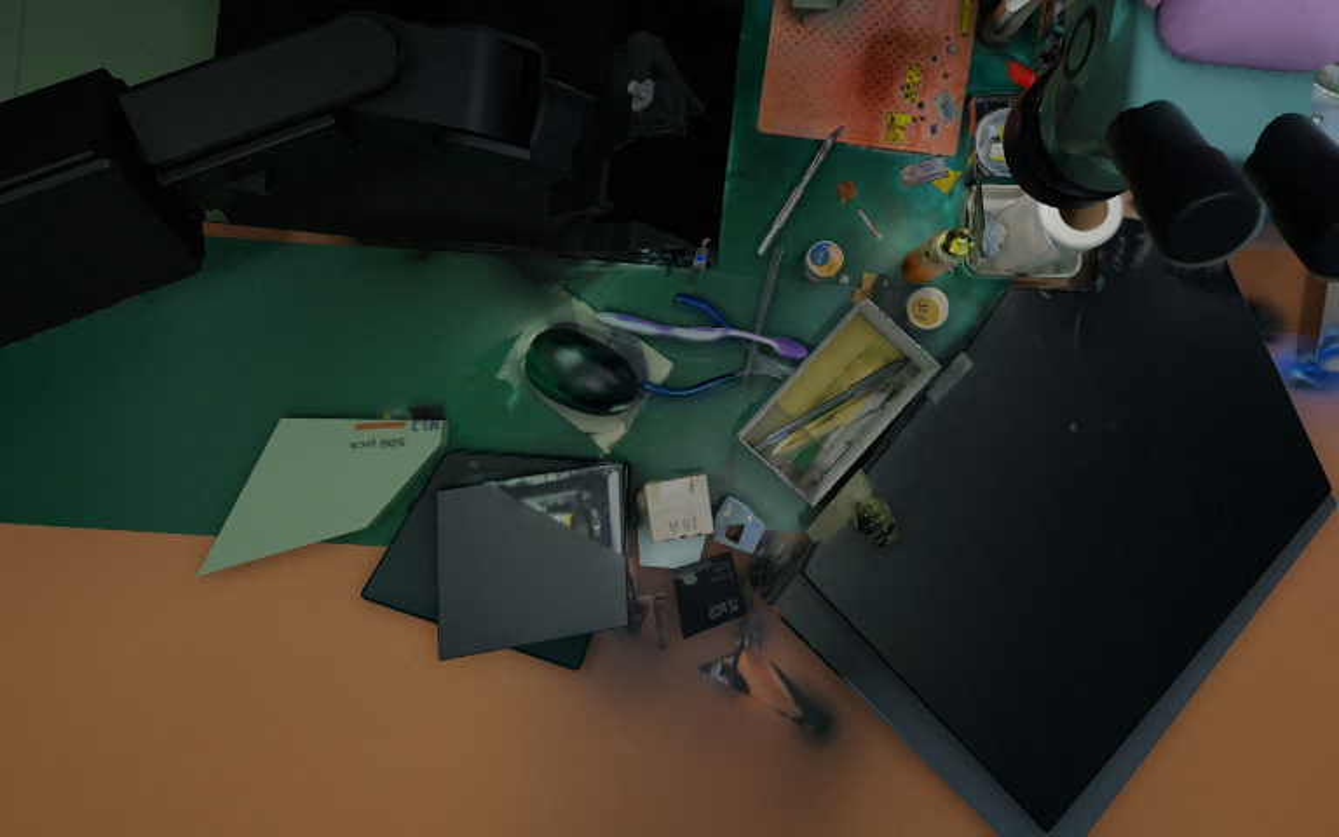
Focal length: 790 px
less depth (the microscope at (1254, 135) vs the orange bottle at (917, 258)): microscope
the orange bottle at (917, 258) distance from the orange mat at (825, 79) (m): 0.187
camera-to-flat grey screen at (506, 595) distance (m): 0.671
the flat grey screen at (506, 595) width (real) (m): 0.165
